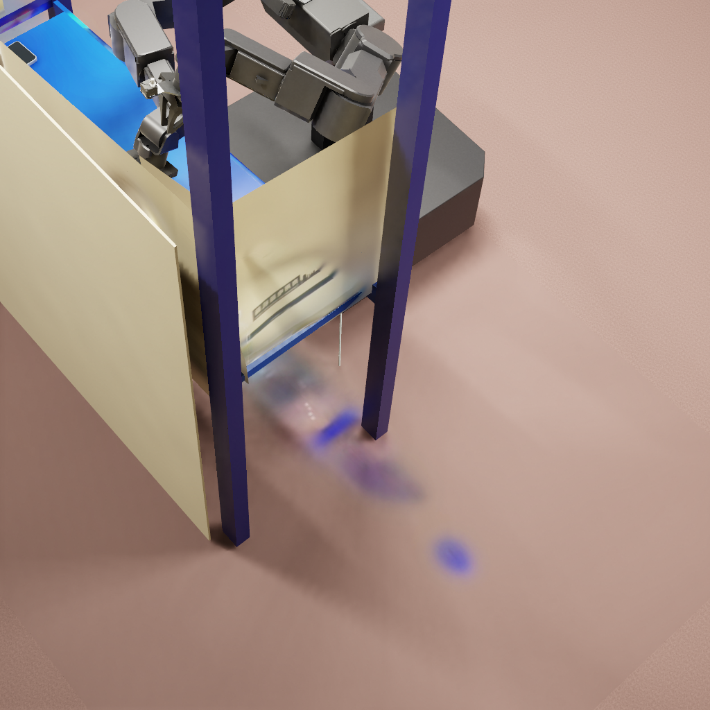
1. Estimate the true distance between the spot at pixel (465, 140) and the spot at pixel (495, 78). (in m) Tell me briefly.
0.54 m or so.
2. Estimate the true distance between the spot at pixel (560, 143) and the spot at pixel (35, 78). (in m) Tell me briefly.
1.88 m or so.
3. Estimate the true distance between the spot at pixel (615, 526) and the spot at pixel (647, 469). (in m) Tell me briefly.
0.19 m or so.
